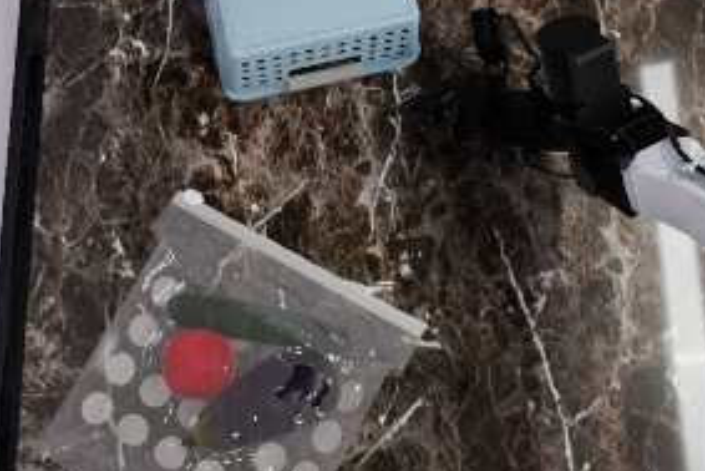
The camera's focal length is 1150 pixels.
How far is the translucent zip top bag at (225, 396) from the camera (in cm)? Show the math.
Actual size ≈ 24.4 cm
Endpoints: (107, 330), (340, 461)
Size in pixels = √((340 - 107)² + (461 - 330)²) = 267 px
Distance from the camera = focal length × actual size / size in pixels = 1150 × 24.4 / 267 = 105.1 cm
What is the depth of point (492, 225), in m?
1.140
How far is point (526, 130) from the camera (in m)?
1.065
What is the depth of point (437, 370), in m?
1.094
